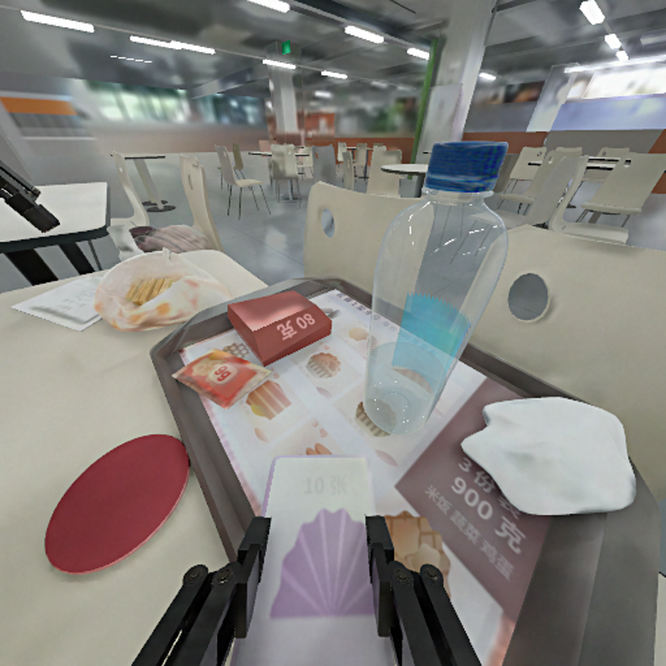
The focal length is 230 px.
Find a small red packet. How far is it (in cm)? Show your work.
Position in the image: (221, 372)
Edges: (207, 397), (232, 355)
Size in pixels = √((232 − 207)² + (397 − 355)²) = 49 px
Actual size ≈ 5.6 cm
Distance from the camera = focal length × actual size / size in pixels = 230 × 5.6 / 49 = 26.3 cm
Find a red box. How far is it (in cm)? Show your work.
Position in the image: (275, 325)
Edges: (242, 338), (312, 303)
Size in pixels = √((312 − 242)² + (338 − 303)²) = 78 px
Actual size ≈ 10.1 cm
Distance from the camera = focal length × actual size / size in pixels = 230 × 10.1 / 78 = 29.8 cm
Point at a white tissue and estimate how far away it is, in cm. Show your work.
Position in the image: (519, 442)
Edges: (543, 398), (551, 514)
Size in pixels = √((551 − 543)² + (514 − 398)²) = 116 px
Actual size ≈ 8.9 cm
Distance from the camera = focal length × actual size / size in pixels = 230 × 8.9 / 116 = 17.6 cm
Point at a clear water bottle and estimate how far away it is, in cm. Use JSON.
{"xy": [442, 233], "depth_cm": 10.5}
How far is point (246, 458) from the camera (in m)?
0.20
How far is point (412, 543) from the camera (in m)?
0.16
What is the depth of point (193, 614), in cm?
7.5
